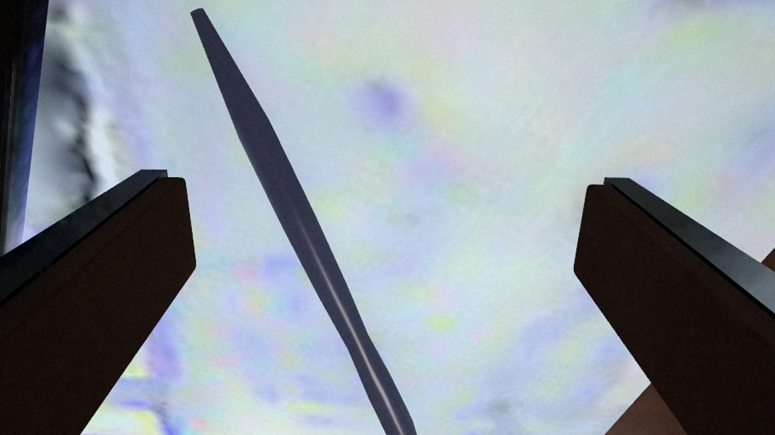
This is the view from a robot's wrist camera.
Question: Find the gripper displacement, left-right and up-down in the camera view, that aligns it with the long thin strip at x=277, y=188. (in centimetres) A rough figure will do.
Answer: left: 2; up: 0

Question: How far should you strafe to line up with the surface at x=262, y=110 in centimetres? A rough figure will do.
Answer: left: 2

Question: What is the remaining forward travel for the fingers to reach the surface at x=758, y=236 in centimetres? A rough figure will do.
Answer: 2

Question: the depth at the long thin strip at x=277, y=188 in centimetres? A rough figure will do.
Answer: 9

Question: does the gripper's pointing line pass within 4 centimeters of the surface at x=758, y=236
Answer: No.

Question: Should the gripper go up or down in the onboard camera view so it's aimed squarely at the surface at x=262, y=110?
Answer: up

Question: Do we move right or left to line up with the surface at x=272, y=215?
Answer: left

